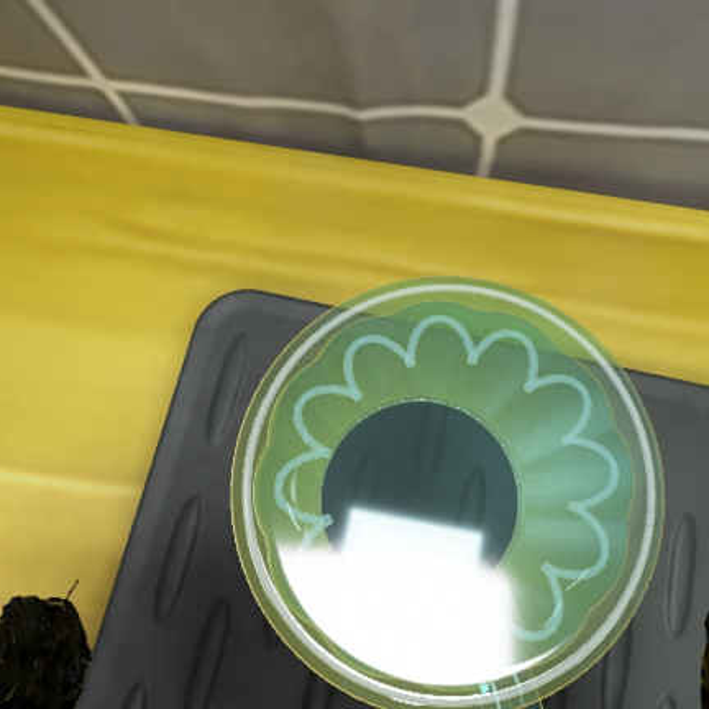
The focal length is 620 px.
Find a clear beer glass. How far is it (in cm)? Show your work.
Position in the image: (471, 435)
Edges: (231, 492), (664, 492)
Span in pixels = 664 - 231 = 433 px
Physical span ≈ 7.0 cm
Depth = focal length × physical span / span in pixels = 620 × 7.0 / 433 = 10.0 cm
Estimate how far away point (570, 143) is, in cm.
25.5
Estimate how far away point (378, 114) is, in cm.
24.7
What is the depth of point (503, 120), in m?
0.244
